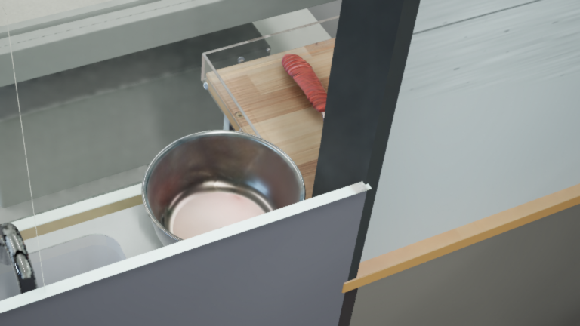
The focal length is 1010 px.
**Question:** how about the spot at <176, 124>, is it farther than 200 cm from the camera
**Answer:** no

**Question:** Give me the range from the camera to the spot at <568, 90>.
**Answer:** approximately 75 cm

**Question:** Quick check: how far is the spot at <334, 93> from the spot at <577, 317>?
**Answer:** approximately 50 cm

**Question:** Let me check the distance from the spot at <177, 109> to the spot at <276, 168>.
**Answer:** approximately 48 cm

**Question:** How distant is the spot at <542, 132> from the spot at <176, 124>?
**Answer:** approximately 58 cm

